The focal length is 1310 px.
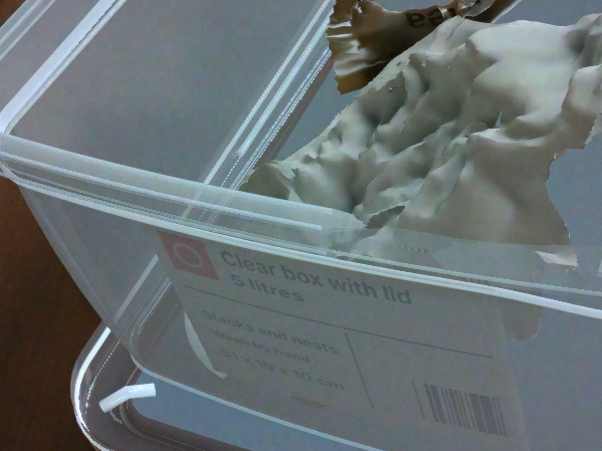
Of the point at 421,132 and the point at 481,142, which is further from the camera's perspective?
the point at 421,132

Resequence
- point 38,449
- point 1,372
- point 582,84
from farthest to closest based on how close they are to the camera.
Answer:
point 1,372 > point 38,449 > point 582,84

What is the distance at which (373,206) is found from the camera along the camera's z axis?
1.154 feet

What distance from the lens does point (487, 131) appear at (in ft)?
1.077

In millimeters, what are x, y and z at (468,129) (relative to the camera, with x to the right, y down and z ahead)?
(44, -25, 340)

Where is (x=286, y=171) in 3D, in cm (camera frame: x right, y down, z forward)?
(-0.4, -1.5, 36.0)

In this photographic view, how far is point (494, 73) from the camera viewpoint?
1.111 feet

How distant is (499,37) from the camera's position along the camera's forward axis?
0.347 metres

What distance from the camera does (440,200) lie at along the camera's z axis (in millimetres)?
329

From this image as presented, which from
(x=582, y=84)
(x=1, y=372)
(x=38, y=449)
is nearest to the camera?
(x=582, y=84)

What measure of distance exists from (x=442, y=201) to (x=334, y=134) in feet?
0.166

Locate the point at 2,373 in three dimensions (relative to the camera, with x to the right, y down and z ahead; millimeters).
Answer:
(-84, 42, 368)

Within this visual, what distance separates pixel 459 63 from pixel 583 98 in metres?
0.039

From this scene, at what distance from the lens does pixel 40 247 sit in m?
0.404

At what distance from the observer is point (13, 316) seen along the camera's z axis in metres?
0.384

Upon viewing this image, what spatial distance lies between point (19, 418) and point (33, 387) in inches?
0.43

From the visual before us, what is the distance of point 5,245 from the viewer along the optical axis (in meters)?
0.408

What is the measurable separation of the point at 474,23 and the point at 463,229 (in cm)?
6.7

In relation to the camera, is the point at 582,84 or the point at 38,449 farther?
the point at 38,449

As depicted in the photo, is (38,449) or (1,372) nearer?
(38,449)

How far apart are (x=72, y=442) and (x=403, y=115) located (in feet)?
0.409

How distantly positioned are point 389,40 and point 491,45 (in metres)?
0.044

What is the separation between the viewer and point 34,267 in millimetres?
398
